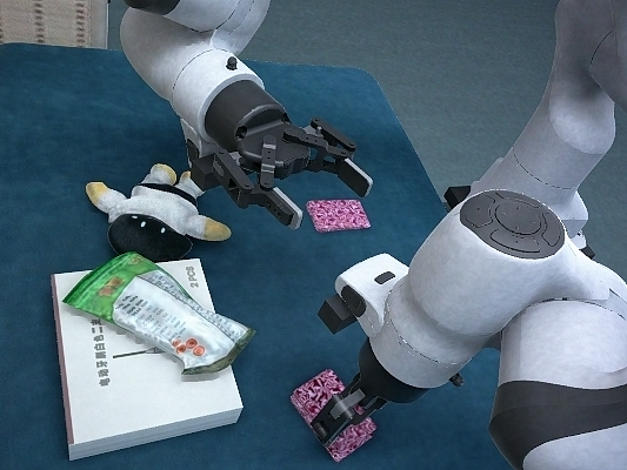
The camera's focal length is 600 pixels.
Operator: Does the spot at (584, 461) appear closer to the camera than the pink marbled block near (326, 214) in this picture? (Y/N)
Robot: Y.
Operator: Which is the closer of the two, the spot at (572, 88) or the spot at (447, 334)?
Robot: The spot at (447, 334).
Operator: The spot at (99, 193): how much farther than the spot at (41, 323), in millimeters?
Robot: 111 mm.
